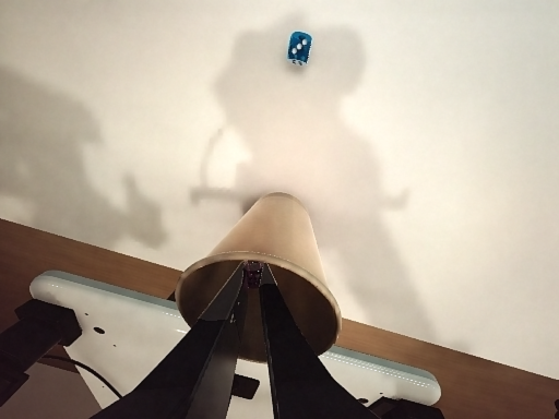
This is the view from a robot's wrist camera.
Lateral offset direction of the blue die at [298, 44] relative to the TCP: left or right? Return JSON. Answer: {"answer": "right"}
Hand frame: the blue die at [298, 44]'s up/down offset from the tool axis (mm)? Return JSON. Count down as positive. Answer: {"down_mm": -114}
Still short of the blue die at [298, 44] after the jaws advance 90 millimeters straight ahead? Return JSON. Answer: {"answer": false}
